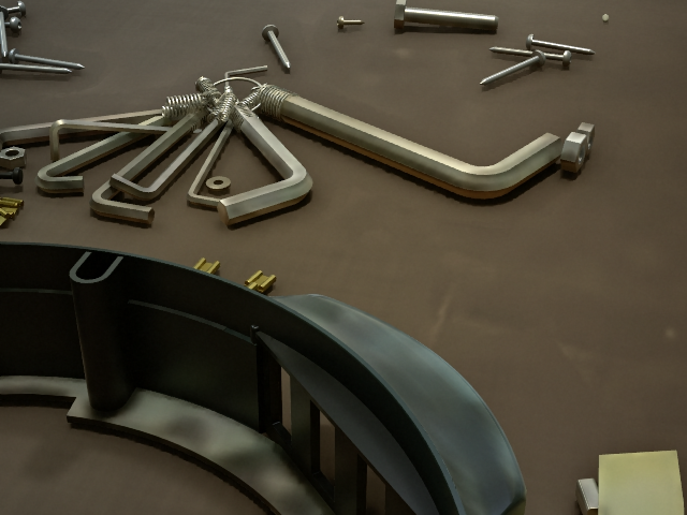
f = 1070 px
what depth is the hex key near (44, 180) at
0.382 m.

How far back from the lens is pixel (82, 218)?
0.371 m.

In this image, is pixel (389, 296) over 0.22 m away from the camera? (Y/N)
Y.

